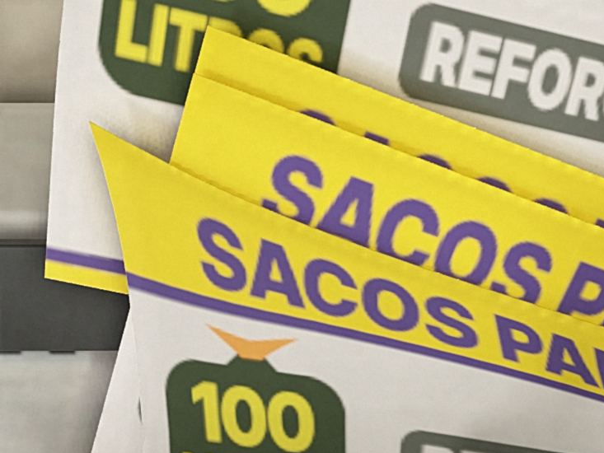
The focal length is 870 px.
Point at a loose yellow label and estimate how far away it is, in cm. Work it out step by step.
Pixel: (577, 254)
Edge pixels: (490, 289), (524, 198)
Span in pixels = sqrt((524 - 490)^2 + (289 - 198)^2) = 97 px
Real span: about 1.6 cm
Depth = focal length * real span / span in pixels = 870 * 1.6 / 97 = 14.4 cm
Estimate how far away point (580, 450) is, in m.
0.152
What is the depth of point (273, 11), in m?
0.129
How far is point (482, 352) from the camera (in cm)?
14.4
